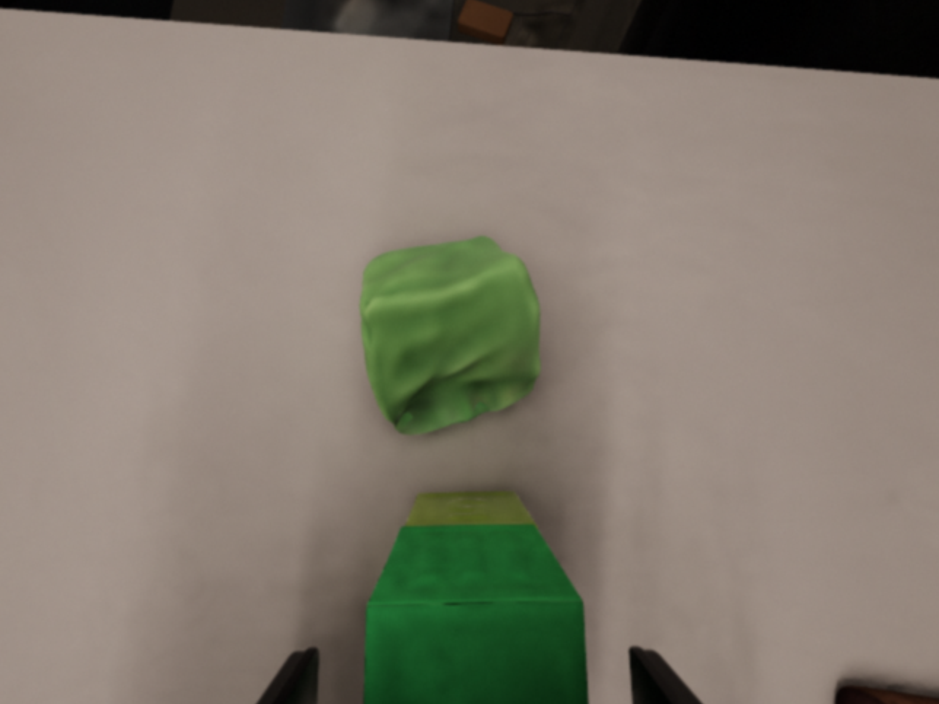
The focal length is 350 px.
Question: If I'm the end effector, what's the offset to the green triangular wedge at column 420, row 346 from my fingertips? Answer in a sentence.
Answer: Along the gripper's own axes, the green triangular wedge is offset from the fingertips by 2.1 centimeters to the left, 10.2 centimeters up and 4.6 centimeters forward.

Question: Relative to where the hand is now, is the surface at column 884, row 193 left or right? Answer in a sentence.
Answer: From the hand's current position, the surface at column 884, row 193 is to the right.

Question: What is the distance between the camera and the surface at column 136, row 646? Answer in a sentence.
Answer: The distance from the camera to the surface at column 136, row 646 is 18.4 centimeters.

Question: How far do I need to slide sideways to line up with the surface at column 136, row 646? Answer in a sentence.
Answer: The lateral offset of the surface at column 136, row 646 from the gripper fingertips is 17.3 centimeters to the left.

Question: I'm aiming for the surface at column 12, row 593: left or right from here? Answer in a sentence.
Answer: To center on the surface at column 12, row 593, the arm must translate left.

Question: Would the hand remain short of the surface at column 12, row 593 following a 4 centimeters forward move along its axis? (yes/no)
Answer: yes

Question: What forward advance puts the fingertips level with the surface at column 884, row 193? Answer in a sentence.
Answer: The surface at column 884, row 193 lies ahead of the gripper tips, along the gripper axis, by 8.7 centimeters.

